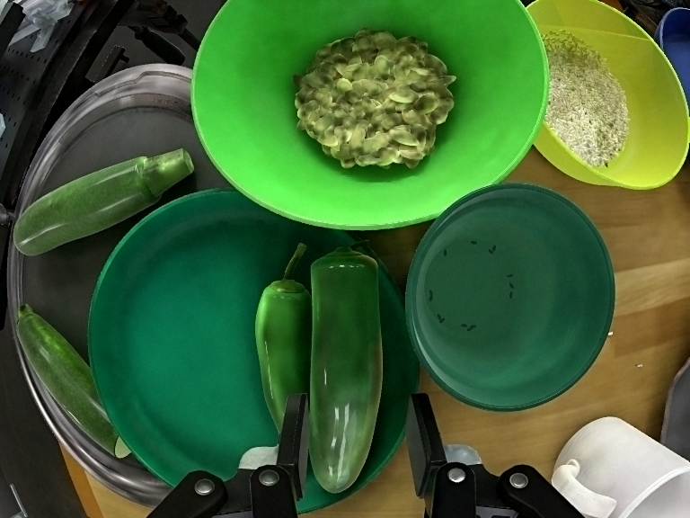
| depth of the dark green cup seen at (527, 263) | 6.0 inches |
| more remote of the pumpkin seeds seen at (393, 128) and the green vegetable seen at (346, 369) | the pumpkin seeds |
| the point at (667, 187) vs the yellow bowl seen at (649, 70) closest | the yellow bowl seen at (649, 70) |
| depth at the point at (88, 150) | 8.8 inches |
| the point at (295, 272) depth from viewpoint | 7.0 inches |
